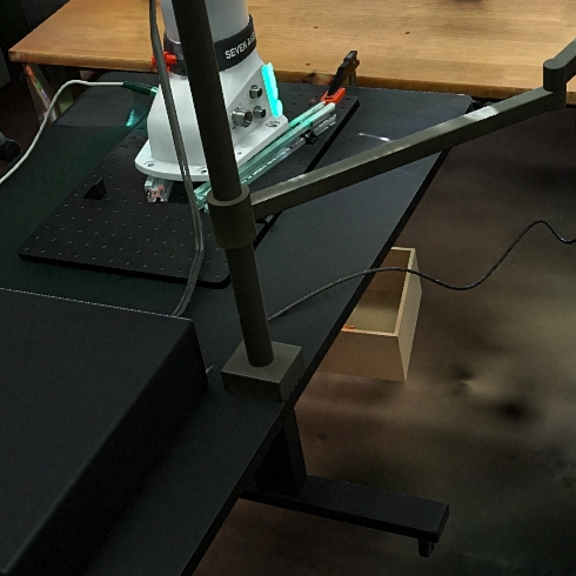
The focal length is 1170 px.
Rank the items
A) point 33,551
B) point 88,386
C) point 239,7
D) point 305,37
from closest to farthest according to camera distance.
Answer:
point 33,551
point 88,386
point 239,7
point 305,37

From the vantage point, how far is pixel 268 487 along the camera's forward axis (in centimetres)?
201.9

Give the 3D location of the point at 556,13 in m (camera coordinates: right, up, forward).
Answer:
(0.423, 0.431, 1.861)

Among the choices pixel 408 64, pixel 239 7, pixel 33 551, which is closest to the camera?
pixel 33 551

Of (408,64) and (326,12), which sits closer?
(408,64)

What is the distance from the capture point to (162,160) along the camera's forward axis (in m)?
1.533

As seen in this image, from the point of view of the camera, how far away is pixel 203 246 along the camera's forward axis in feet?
4.624

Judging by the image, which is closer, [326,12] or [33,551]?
[33,551]

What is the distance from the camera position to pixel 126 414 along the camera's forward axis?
1.098m

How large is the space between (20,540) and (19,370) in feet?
0.758

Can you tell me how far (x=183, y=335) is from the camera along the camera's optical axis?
1182mm

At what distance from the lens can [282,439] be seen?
6.313 feet

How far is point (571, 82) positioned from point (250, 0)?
648 mm

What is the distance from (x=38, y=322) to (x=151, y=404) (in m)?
0.176

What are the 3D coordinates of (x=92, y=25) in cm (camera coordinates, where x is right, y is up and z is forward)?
(-34.4, 46.1, 208.4)

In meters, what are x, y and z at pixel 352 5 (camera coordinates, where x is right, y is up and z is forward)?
(0.108, 0.476, 1.996)

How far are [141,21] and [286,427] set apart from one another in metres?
0.752

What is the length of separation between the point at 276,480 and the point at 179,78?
77.7 centimetres

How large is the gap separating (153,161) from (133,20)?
619 millimetres

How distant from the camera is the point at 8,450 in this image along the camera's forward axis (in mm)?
1075

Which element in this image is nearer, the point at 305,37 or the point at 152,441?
the point at 152,441

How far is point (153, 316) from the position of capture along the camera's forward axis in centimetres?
120.9

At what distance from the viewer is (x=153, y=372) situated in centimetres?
113.9
